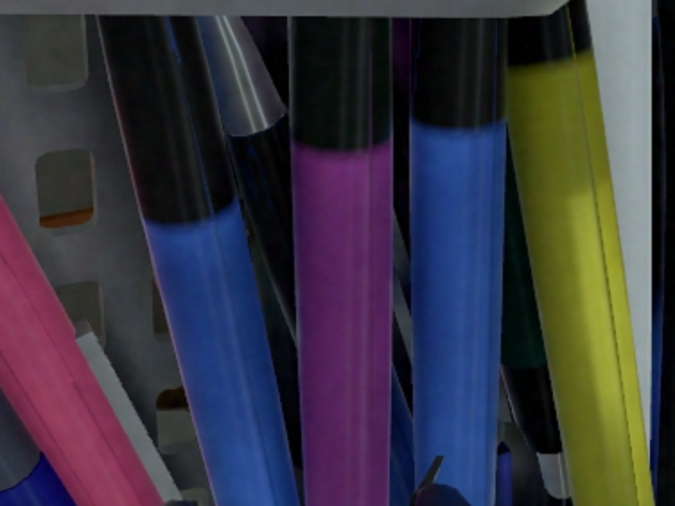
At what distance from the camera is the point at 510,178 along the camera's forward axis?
5.78 inches

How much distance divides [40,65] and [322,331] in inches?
25.70

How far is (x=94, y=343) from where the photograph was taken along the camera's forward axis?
153mm

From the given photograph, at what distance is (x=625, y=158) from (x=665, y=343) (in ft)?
0.12

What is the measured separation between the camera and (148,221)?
13.5 centimetres

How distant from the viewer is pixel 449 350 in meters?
0.15

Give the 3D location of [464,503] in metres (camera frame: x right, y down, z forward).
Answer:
(0.011, 0.022, 0.105)

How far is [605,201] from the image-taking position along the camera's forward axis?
0.14 m

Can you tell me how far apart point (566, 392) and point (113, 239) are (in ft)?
0.20

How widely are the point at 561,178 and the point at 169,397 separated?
26.34 inches

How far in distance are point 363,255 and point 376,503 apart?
0.120 feet

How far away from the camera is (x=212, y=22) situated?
0.13 meters

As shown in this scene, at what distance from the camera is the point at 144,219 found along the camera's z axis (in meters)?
0.14

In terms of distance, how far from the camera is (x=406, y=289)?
0.15 m

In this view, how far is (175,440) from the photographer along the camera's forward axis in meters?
0.89

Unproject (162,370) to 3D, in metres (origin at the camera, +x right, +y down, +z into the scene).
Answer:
(-0.024, 0.016, 0.166)

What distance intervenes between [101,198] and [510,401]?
0.06 meters

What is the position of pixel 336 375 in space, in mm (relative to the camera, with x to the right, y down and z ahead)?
(0, 14, 141)
